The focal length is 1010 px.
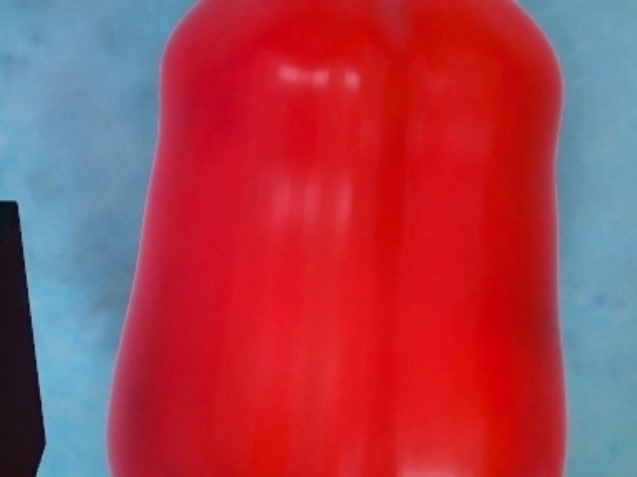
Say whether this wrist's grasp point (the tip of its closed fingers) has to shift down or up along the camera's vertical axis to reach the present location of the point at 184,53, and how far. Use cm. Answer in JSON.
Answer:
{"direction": "up", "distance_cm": 2.5}

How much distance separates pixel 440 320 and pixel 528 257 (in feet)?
0.035

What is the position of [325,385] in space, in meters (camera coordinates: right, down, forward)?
(0.001, 0.013, 0.086)

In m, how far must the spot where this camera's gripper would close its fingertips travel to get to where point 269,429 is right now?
0.011

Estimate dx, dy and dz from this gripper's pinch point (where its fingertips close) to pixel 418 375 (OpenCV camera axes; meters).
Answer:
(0.006, 0.004, 0.003)

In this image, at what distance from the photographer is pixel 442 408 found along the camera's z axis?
0.090m

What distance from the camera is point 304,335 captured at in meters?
0.087

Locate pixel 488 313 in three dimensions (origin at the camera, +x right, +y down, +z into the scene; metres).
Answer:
(0.015, 0.007, 0.090)

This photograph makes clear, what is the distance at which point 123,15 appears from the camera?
0.399 feet

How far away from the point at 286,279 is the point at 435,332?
0.046ft

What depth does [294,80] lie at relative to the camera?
8.5cm

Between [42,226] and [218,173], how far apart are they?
46 mm

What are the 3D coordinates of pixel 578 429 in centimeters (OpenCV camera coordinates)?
(3.6, 2.7, 14.0)

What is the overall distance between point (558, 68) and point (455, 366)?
2.9cm

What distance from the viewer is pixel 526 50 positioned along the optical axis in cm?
9.0

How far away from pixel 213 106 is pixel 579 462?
0.083m

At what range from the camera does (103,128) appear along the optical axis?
125mm

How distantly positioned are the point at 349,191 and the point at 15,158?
0.056 meters

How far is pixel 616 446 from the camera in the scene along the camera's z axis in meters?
0.141

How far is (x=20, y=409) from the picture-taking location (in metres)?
0.078

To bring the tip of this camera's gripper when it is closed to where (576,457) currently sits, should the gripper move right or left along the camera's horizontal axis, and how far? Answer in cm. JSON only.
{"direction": "right", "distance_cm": 3.4}

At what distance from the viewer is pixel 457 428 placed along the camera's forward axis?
90mm
